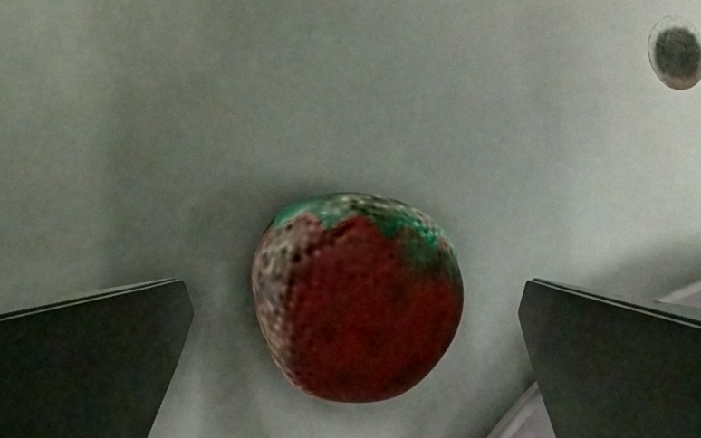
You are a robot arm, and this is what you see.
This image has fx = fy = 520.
### What distance separates the red strawberry at <390, 299> from the camera?
approx. 3.9 inches

### Find the distance between pixel <464, 335> and the red strawberry at <390, 299>.
approx. 2.1 inches

### Tell me how far into the scene pixel <441, 234> sits, measured from the camera.
approx. 4.5 inches

### camera to pixel <211, 269> distance pls
approx. 5.2 inches

### How far is pixel <696, 3> from me, looking through this camera?
approx. 6.5 inches

### Where along the depth axis is pixel <156, 323>, counting from the camera?
approx. 3.9 inches

### Is pixel <464, 335> in excess of 10 inches from the lens?
no

### From this vantage point, how far off is pixel <504, 409>?
approx. 5.6 inches

